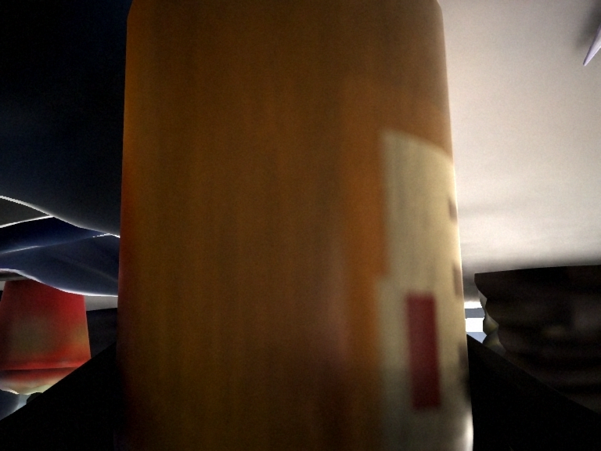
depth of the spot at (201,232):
82 mm
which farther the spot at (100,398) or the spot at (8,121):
the spot at (8,121)
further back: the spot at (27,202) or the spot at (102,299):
the spot at (102,299)
